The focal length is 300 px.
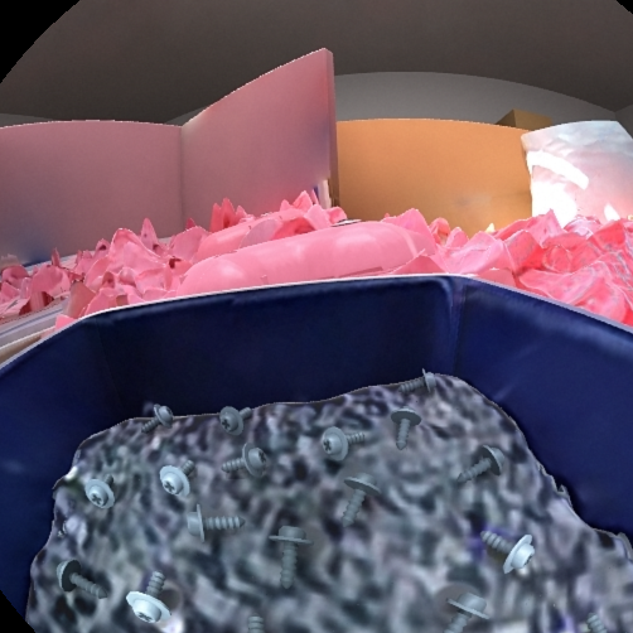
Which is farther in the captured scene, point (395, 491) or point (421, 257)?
point (421, 257)

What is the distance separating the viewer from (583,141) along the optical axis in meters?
0.362

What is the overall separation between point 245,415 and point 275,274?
7.4cm

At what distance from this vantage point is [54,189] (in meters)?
0.561

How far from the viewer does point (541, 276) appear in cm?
15.5

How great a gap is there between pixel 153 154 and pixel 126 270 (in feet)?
2.701

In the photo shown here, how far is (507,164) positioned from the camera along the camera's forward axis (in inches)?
29.48

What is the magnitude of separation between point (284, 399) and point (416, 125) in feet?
3.308

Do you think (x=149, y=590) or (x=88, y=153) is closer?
(x=149, y=590)

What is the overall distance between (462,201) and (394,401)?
959 mm

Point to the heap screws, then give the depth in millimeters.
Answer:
[576,568], 22 millimeters

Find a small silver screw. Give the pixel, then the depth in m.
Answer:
(362, 483), 0.045 m

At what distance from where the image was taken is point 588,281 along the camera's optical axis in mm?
117

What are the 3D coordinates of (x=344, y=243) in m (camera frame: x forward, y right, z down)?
(0.128, 0.012, -0.032)

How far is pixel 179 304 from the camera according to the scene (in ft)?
0.314

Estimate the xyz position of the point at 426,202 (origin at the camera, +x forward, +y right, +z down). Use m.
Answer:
(0.856, 0.344, -0.371)

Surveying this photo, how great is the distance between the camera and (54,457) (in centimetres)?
5.0

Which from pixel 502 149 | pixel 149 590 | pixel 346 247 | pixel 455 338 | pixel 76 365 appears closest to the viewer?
pixel 149 590

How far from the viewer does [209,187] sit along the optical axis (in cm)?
82.4
